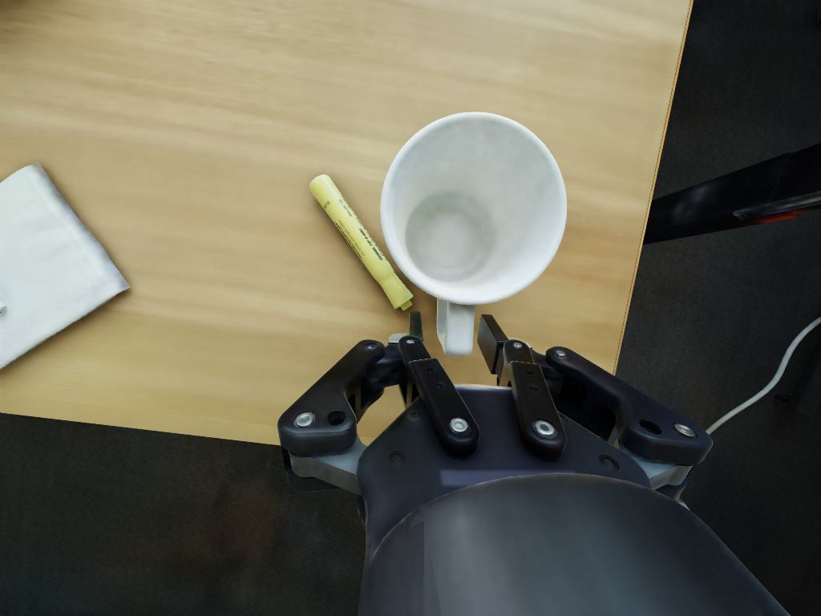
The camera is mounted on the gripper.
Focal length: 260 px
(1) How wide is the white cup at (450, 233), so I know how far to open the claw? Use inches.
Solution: I'd estimate 3.7 in.
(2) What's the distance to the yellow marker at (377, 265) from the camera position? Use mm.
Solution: The yellow marker at (377, 265) sits about 205 mm away.
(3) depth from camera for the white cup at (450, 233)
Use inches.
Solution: I'd estimate 8.5 in.
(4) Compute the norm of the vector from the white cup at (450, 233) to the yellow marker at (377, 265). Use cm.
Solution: ~6.7 cm
